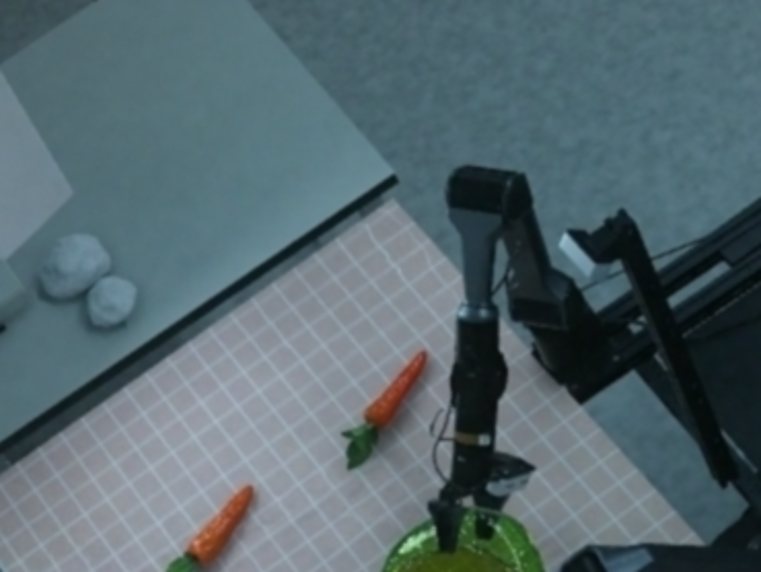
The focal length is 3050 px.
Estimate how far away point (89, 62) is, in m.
5.027
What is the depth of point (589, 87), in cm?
571.3
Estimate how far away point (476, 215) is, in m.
4.036
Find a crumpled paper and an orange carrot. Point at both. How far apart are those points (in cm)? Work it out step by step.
Crumpled paper: pixel (85, 256), depth ≈ 472.0 cm
Orange carrot: pixel (373, 416), depth ≈ 439.4 cm
Offset in the image plane ≈ 52.5 cm
Depth offset = 472.0 - 439.4 = 32.6 cm
Total distance = √(offset in the image plane² + depth offset²) = √(52.5² + 32.6²) = 61.8 cm
